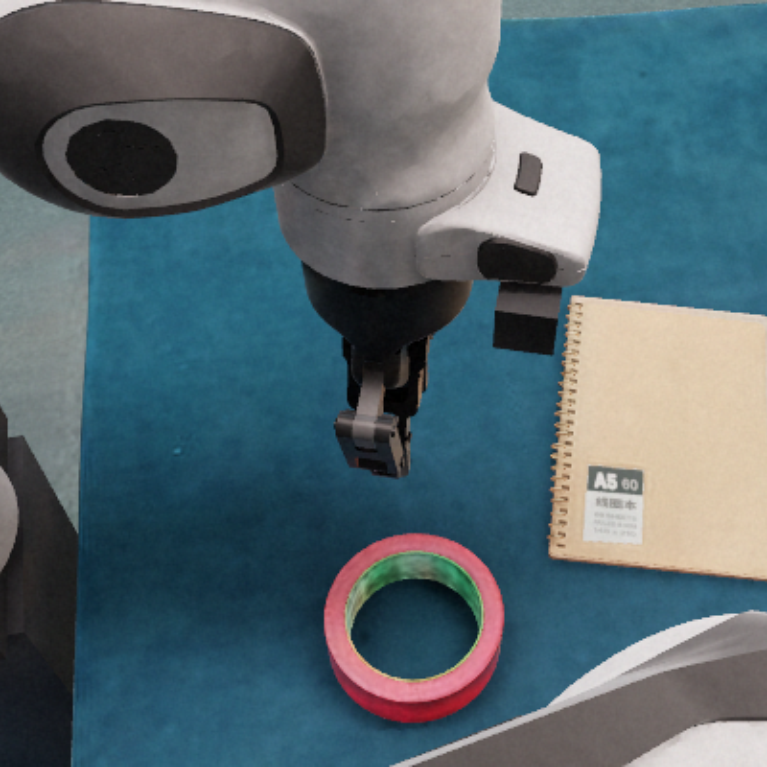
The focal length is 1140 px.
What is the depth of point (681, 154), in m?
0.94
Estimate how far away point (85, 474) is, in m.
0.74
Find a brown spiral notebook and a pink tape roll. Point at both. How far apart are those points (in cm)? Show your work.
Brown spiral notebook: at (658, 453), depth ≈ 76.8 cm
Pink tape roll: at (346, 587), depth ≈ 66.6 cm
Gap across the image ≈ 20.9 cm
Depth gap = 76.8 − 66.6 = 10.2 cm
Straight-line distance = √(gap across the image² + depth gap²) = √(20.9² + 10.2²) = 23.3 cm
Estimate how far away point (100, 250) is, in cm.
84.3
